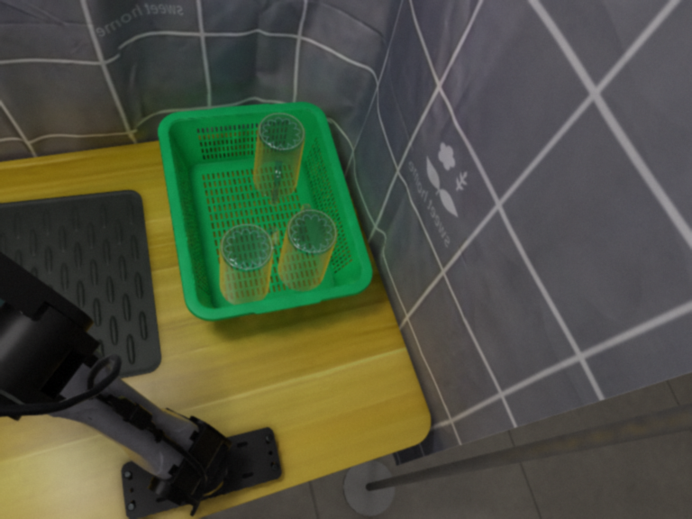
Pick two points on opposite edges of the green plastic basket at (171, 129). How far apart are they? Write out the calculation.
Actual span: about 26.5 cm
Edge pixels: (171, 220), (348, 192)
Apparent span = sqrt((348 - 171)^2 + (220 - 192)^2) = 179 px
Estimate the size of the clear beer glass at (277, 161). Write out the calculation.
Actual span: about 14.4 cm
Edge pixels: (272, 205), (284, 112)
Apparent span = sqrt((284 - 272)^2 + (205 - 112)^2) = 94 px
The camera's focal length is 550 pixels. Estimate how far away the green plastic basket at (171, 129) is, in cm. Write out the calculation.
Distance from the camera = focal length * actual span / apparent span = 550 * 26.5 / 179 = 81.4 cm
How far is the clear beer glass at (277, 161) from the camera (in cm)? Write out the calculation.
Distance from the camera = focal length * actual span / apparent span = 550 * 14.4 / 94 = 84.3 cm
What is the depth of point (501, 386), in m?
0.62
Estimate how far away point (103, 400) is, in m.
0.47
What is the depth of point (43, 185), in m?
0.86
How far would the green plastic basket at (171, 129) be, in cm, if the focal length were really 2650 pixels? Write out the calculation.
Distance from the camera = focal length * actual span / apparent span = 2650 * 26.5 / 179 = 392.3 cm
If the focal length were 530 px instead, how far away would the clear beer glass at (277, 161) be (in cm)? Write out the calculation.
Distance from the camera = focal length * actual span / apparent span = 530 * 14.4 / 94 = 81.2 cm
